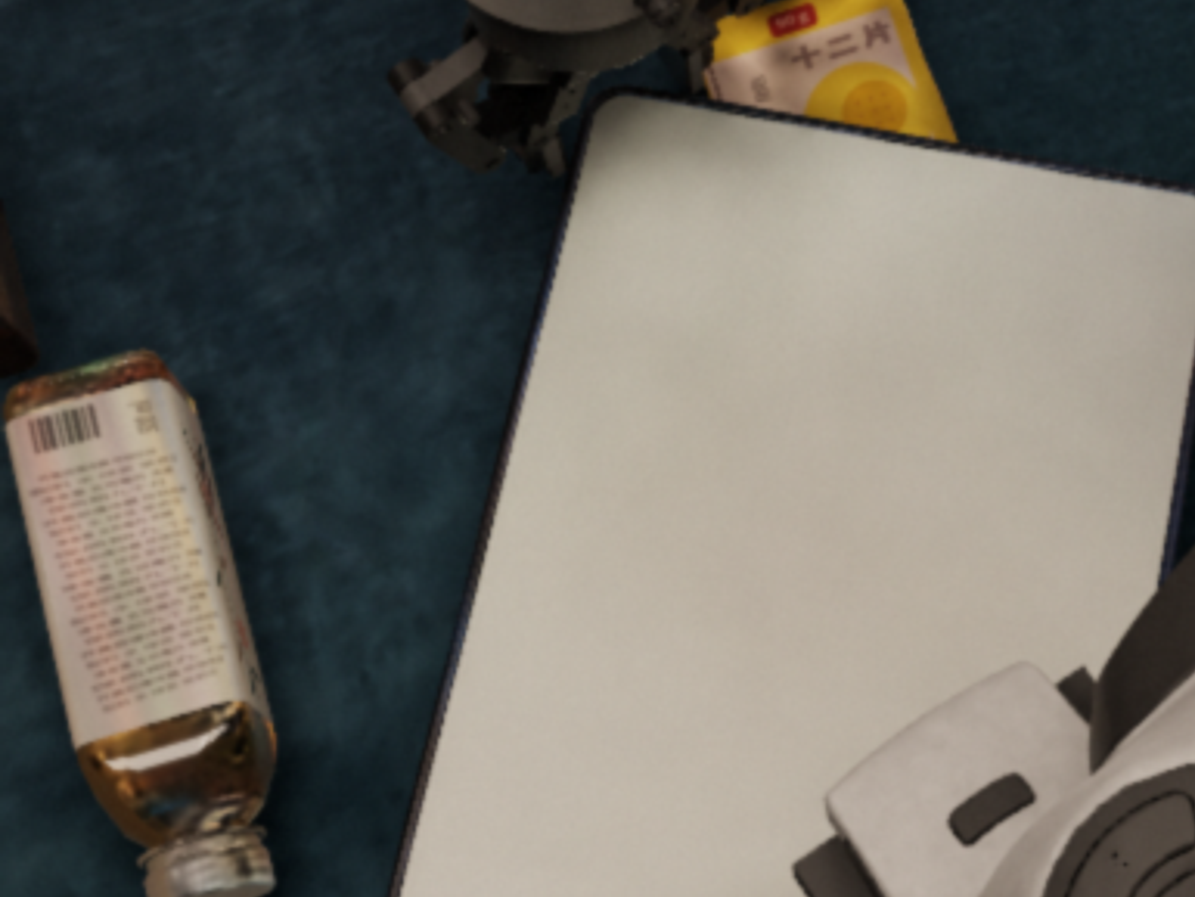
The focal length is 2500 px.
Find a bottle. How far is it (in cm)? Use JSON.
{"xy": [107, 625], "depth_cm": 80.0}
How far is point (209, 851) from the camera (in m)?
0.787
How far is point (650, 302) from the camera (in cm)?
84.9
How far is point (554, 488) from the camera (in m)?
0.829
